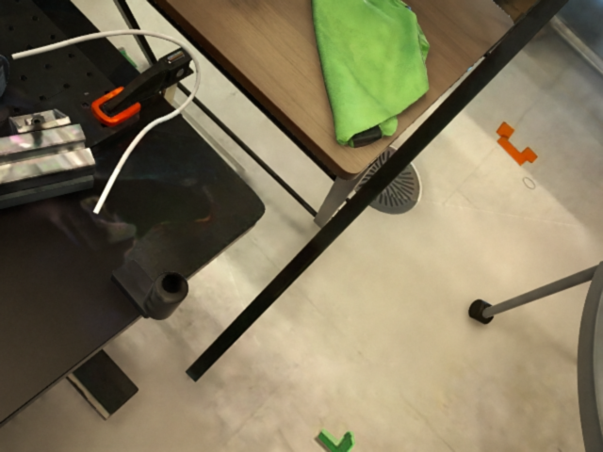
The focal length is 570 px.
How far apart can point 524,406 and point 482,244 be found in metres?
0.441

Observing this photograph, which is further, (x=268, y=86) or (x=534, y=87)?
(x=534, y=87)

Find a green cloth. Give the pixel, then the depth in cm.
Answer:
[373,43], 71.2 cm

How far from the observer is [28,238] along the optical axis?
1.499ft

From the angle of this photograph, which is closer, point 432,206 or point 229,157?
point 229,157

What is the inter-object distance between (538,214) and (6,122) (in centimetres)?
158.7

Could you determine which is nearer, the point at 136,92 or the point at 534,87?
the point at 136,92

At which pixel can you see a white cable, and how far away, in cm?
[187,102], 46.9 cm

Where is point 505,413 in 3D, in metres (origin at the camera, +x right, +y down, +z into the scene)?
(0.497, 0.458, 1.385)

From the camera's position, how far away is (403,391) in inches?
51.77

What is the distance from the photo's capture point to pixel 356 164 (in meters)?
0.622

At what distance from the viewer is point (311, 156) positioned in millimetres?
881

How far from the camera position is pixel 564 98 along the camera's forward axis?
2045 millimetres

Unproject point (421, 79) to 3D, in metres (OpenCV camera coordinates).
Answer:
(0.146, -0.179, 0.693)

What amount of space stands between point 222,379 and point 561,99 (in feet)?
5.211

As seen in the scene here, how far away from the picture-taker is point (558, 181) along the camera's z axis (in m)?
1.833

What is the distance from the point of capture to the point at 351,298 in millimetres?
1373

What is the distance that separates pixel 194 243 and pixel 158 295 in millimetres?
95

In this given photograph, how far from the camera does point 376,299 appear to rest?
1396 mm
